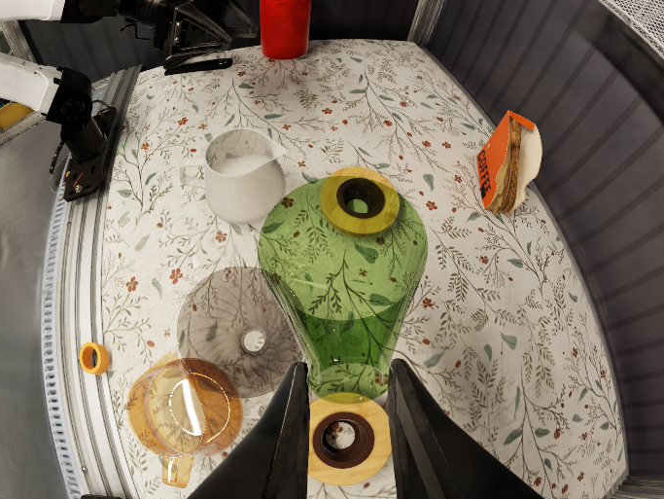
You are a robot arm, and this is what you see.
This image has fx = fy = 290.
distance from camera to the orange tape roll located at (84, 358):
24.7 centimetres.
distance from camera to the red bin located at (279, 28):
45.2 centimetres.
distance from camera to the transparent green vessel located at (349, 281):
10.6 centimetres.
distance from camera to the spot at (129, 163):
38.0 centimetres.
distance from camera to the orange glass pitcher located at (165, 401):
25.5 centimetres.
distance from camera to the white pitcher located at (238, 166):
38.2 centimetres.
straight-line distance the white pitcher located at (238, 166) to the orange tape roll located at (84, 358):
32.8 centimetres.
